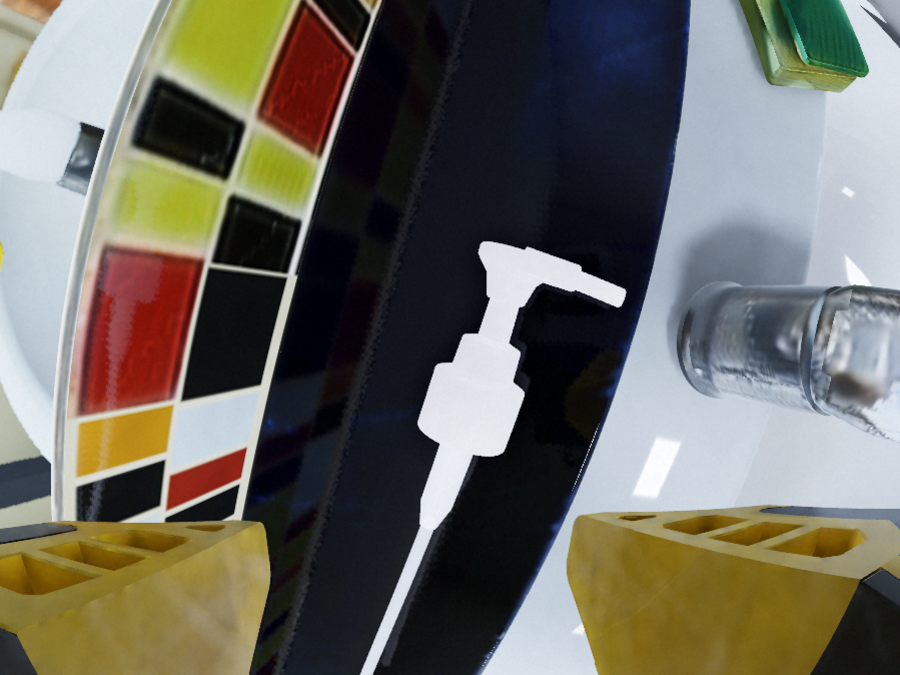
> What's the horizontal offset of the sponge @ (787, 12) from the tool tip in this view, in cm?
right by 19 centimetres
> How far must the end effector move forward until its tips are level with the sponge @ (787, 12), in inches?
3 inches
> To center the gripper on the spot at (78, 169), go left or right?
left
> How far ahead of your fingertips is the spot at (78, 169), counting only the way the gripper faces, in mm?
11 millimetres
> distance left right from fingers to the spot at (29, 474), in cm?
left by 9 centimetres
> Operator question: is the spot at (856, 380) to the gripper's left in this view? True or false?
false
